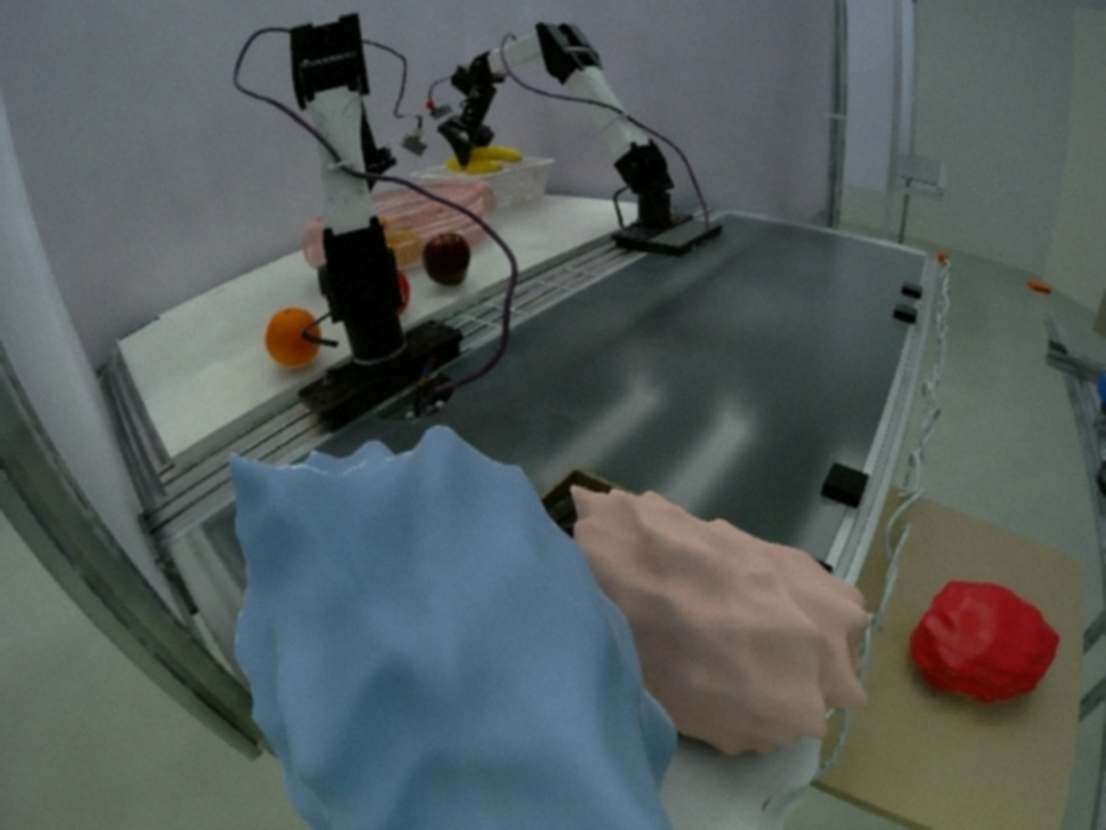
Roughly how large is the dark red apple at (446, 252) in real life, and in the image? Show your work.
Actual size ≈ 8.4 cm
Edge pixels: (446, 233), (446, 286)
Apparent size = 286 - 233 = 53 px
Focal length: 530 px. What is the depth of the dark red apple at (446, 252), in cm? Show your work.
Depth = focal length × actual size / apparent size = 530 × 8.4 / 53 = 84.0 cm
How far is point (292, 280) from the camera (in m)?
0.99
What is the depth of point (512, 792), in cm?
9.8
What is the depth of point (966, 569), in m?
0.36
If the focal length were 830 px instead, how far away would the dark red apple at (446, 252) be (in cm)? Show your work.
Depth = focal length × actual size / apparent size = 830 × 8.4 / 53 = 131.5 cm
